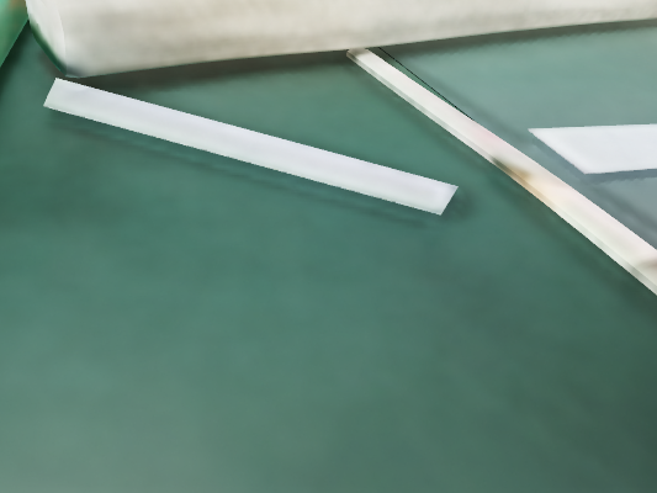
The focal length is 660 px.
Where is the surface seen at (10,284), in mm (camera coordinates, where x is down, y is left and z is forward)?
(6, 50, 106)

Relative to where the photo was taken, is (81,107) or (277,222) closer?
(277,222)

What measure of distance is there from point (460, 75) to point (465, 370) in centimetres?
13.1

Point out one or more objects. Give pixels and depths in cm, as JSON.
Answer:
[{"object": "wide white strip", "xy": [655, 153], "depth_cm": 17.1}, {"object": "long white strip", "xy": [157, 122], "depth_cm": 15.0}]

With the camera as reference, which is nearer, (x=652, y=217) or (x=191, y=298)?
(x=191, y=298)

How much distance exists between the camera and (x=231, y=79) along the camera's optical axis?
182 millimetres

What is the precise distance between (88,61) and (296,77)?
0.187ft

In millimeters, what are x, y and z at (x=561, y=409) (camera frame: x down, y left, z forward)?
(25, -35, 97)

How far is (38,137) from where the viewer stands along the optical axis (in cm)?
14.4

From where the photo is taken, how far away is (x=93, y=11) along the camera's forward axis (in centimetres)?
15.5

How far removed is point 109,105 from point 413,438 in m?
0.107

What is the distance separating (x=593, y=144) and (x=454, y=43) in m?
0.081

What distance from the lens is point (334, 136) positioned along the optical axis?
0.162 metres

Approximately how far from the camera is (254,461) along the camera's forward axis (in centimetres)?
8.4

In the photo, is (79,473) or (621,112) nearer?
(79,473)

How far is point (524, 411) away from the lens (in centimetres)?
9.6

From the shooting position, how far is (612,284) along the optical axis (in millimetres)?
125

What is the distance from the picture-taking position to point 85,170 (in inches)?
5.33
